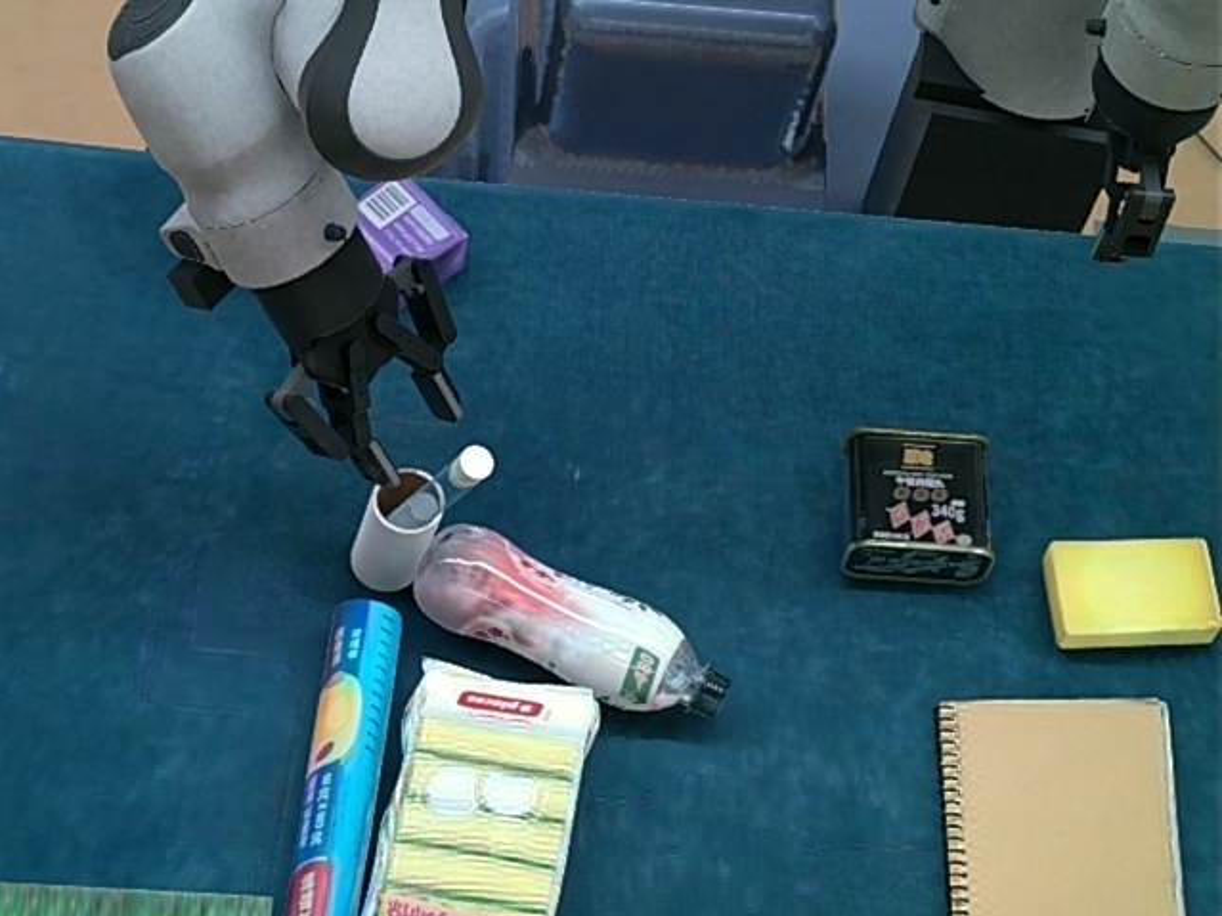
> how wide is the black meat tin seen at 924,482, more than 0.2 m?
No.
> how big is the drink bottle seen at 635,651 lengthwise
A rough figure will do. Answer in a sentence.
It comes to about 0.2 m.
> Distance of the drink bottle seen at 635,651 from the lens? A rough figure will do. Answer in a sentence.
The depth is 2.1 m.
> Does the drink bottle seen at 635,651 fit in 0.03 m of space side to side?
No.
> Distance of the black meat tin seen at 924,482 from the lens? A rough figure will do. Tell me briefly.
Estimated at 2.2 m.
